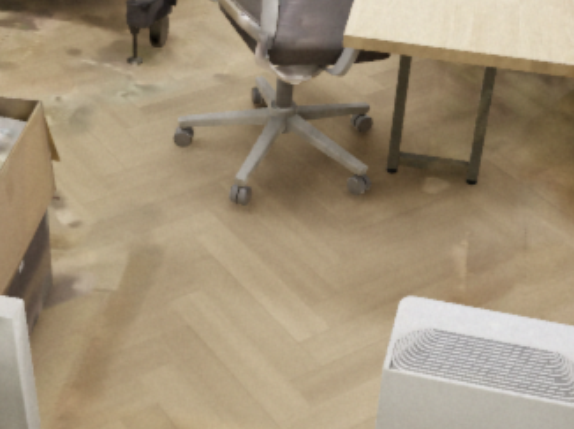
[request] is the spot at pixel (206,280) closer than 6 metres to the camera
A. No
B. Yes
[reply] B.
[request] I want to know how far the spot at pixel (490,185) is from the spot at pixel (326,48).
A. 0.35 metres
B. 0.18 metres
C. 0.67 metres
D. 1.30 metres
[reply] C.
[request] How far away from the viewer does the spot at pixel (326,48) sit?
A. 2.96 metres
B. 5.22 metres
[reply] A.
